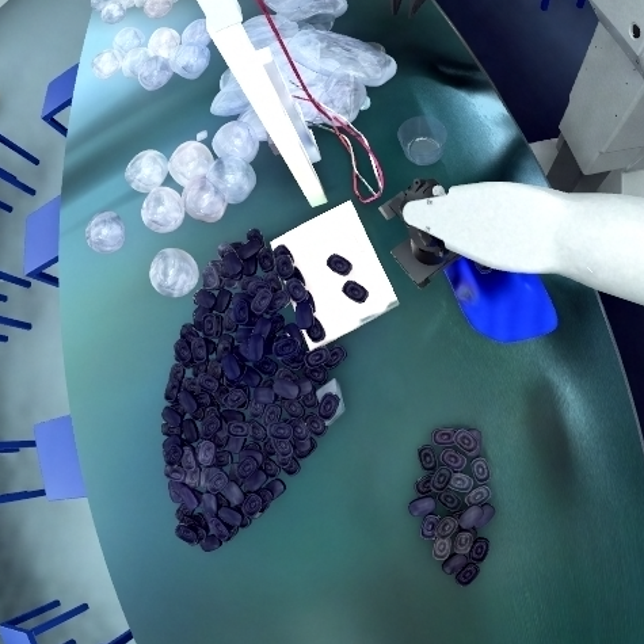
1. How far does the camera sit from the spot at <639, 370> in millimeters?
1262 millimeters
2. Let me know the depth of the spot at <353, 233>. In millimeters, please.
790 millimeters
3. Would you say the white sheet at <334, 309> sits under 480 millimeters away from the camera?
no
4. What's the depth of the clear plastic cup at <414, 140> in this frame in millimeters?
811 millimeters
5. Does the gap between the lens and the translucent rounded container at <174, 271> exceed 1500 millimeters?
no
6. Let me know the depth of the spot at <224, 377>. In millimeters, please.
786 millimeters
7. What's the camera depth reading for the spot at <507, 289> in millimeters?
710 millimeters
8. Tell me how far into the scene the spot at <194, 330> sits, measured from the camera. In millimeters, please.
815 millimeters
